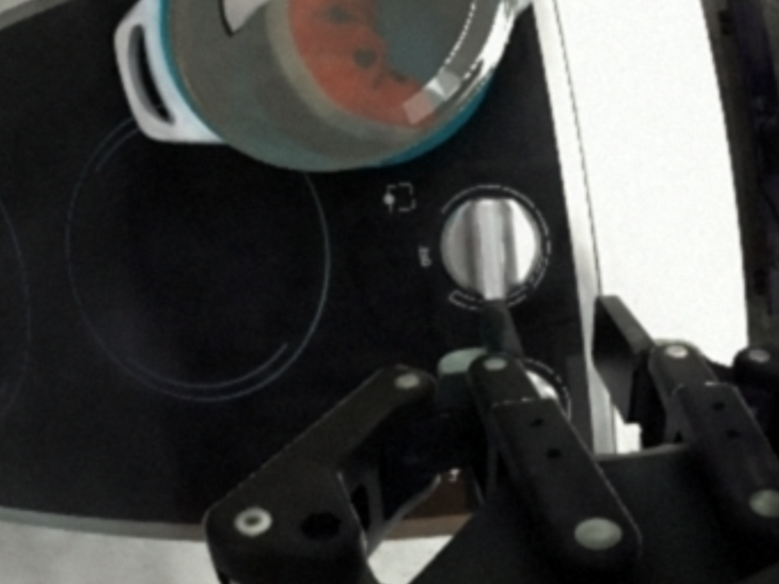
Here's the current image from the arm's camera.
89 mm: is the stove knob seen at <491, 227> wider than that? Yes or no?

no

which one closer to camera, the blue pot seen at <166, 81> or the stove knob seen at <491, 227>?

the blue pot

